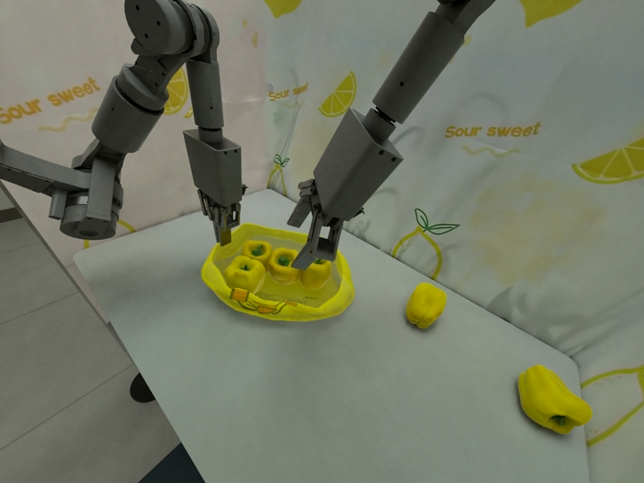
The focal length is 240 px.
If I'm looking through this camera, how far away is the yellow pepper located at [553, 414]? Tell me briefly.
Approximately 36 cm.
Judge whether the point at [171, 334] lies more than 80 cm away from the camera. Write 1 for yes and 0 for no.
0
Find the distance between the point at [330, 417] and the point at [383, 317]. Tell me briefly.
approx 22 cm
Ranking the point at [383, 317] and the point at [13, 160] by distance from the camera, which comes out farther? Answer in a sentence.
The point at [383, 317] sits farther back.
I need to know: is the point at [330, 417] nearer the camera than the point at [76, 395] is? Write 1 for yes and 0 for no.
1
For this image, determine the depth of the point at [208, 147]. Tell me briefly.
34 cm from the camera.
